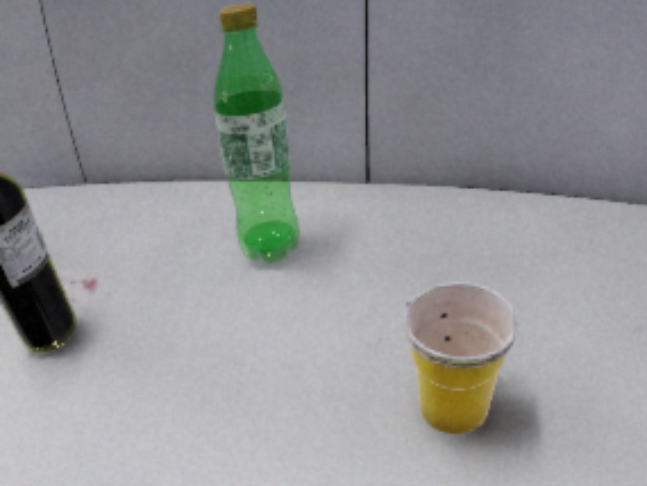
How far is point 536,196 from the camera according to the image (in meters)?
0.649

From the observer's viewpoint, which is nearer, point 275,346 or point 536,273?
point 275,346

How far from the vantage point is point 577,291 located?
19.94 inches

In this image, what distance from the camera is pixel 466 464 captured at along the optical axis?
1.218 ft

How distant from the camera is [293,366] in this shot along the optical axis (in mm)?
466

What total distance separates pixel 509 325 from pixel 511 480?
0.106m

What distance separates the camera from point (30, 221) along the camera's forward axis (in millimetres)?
465

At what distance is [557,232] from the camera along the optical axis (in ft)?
1.924

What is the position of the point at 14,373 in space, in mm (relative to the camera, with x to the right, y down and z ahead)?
(-295, 108, 497)

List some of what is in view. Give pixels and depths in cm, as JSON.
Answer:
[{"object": "yellow cup", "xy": [461, 389], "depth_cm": 35.6}, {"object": "green soda bottle", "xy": [239, 94], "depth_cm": 47.9}]

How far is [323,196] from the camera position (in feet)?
2.237

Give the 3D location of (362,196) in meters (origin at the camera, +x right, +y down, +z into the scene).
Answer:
(0.043, -0.053, 0.674)

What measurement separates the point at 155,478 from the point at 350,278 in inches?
10.11

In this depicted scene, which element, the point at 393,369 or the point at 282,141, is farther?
the point at 282,141

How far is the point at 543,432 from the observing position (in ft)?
1.260

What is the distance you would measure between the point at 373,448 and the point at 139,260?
34.8 centimetres

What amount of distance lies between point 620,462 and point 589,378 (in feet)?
0.270
